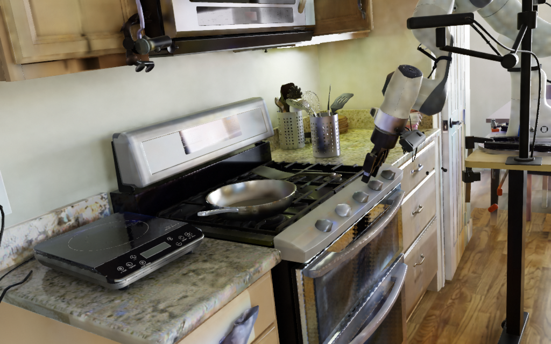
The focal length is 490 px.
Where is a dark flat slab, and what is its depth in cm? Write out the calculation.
Pixel: (99, 261)
Edges: (65, 273), (189, 224)
Apparent size = √((189 - 65)² + (273 - 224)²) = 133 px
Actual size ≈ 31.4 cm
Distance = focal length × actual size / apparent size = 490 × 31.4 / 133 = 115.7 cm
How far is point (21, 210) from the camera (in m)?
1.358
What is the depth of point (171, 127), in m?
1.607
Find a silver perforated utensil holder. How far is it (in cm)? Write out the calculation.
Pixel: (319, 126)
Edges: (311, 136), (339, 134)
Apparent size = √((339 - 311)² + (136 - 134)²) = 28 px
Actual size ≈ 11.8 cm
Distance = focal length × actual size / apparent size = 490 × 11.8 / 28 = 206.5 cm
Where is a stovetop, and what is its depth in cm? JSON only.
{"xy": [312, 201], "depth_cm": 149.9}
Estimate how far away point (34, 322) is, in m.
1.166
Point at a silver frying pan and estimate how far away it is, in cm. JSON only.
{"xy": [265, 200], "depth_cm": 152.1}
